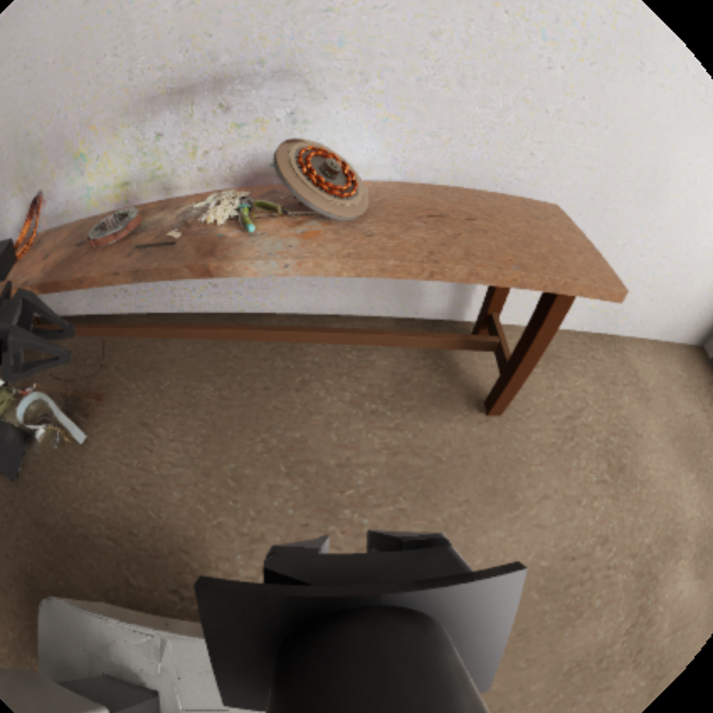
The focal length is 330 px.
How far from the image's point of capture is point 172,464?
0.772 metres

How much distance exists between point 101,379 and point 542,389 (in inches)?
60.84

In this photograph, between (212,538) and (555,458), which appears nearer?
(212,538)

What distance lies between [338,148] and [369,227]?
32.4 centimetres

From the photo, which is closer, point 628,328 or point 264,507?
point 264,507

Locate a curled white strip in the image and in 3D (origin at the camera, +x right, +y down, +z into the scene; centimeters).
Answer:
(64, 422), at (-101.1, 23.7, 80.0)

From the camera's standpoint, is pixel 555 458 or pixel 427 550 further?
pixel 555 458

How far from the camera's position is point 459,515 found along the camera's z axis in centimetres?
71.8

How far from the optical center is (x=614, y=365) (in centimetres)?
102.2

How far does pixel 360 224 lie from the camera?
0.565m

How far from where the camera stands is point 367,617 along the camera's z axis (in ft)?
0.224

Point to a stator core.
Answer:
(132, 219)

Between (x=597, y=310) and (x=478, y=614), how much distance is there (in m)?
1.354

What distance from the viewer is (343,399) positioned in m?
0.930

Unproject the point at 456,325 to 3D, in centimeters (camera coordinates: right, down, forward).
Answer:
(35.7, -11.0, 112.8)

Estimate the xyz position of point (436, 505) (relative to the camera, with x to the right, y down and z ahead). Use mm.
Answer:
(203, 365, 737)

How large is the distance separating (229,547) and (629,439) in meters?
1.261

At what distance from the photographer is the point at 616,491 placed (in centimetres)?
71.8

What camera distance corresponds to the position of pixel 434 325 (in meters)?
1.125
